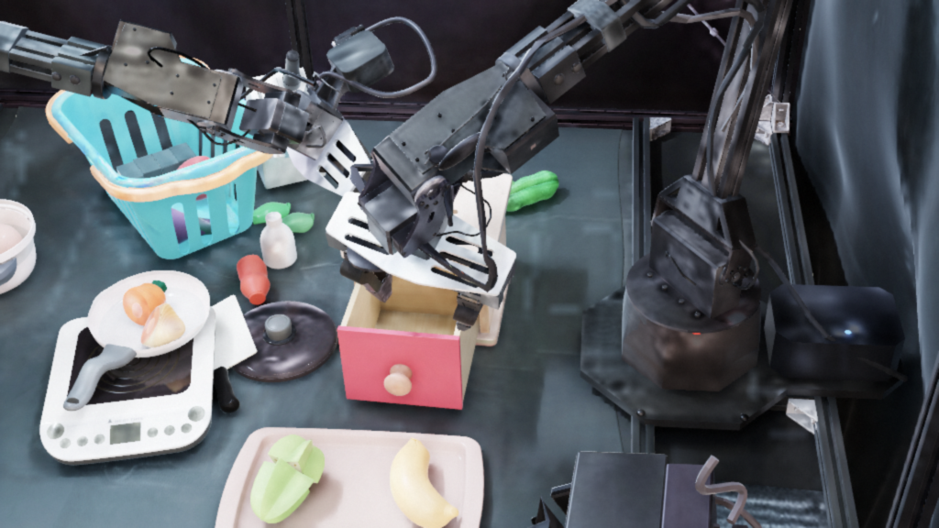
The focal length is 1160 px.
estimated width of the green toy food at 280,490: 4.5 cm
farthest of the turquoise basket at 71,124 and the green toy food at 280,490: The turquoise basket
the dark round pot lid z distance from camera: 117.0 cm
